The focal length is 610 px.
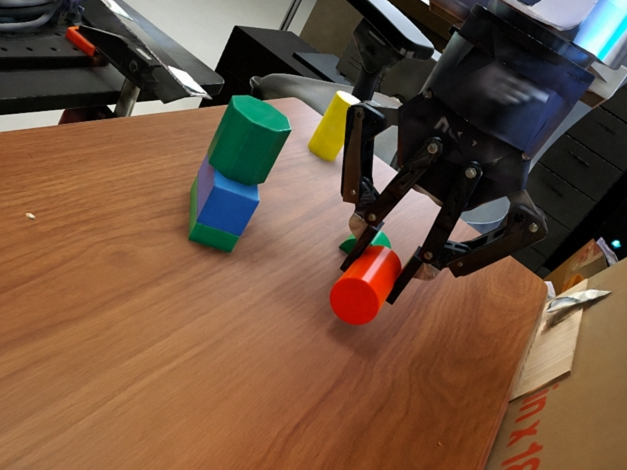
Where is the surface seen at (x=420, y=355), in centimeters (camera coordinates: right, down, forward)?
(7.1, 7.9, 39.8)

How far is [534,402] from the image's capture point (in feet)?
1.412

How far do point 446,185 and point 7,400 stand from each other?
0.804 ft

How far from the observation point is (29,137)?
1.239 feet

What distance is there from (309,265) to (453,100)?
15.7 cm

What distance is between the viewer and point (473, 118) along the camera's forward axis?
30.9 cm

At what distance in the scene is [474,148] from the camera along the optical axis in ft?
1.113

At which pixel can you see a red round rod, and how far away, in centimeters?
[354, 287], 34.7 centimeters

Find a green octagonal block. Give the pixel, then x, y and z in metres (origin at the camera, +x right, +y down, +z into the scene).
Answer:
[253, 153], at (-0.035, -0.048, 0.355)

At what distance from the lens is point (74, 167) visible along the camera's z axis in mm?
376

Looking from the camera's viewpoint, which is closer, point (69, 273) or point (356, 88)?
point (69, 273)

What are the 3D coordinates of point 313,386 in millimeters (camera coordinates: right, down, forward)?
(0, 81, 325)

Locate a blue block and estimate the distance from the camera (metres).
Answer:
(215, 204), 0.358 metres

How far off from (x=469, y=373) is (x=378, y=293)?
0.110 meters

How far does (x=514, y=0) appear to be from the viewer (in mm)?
264

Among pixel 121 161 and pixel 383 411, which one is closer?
pixel 383 411

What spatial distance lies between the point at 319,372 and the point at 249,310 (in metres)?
0.054

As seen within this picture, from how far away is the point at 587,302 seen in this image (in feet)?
1.823

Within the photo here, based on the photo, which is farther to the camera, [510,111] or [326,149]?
[326,149]

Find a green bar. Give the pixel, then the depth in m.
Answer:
[229,240], 0.376 m

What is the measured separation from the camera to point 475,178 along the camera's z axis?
1.108ft
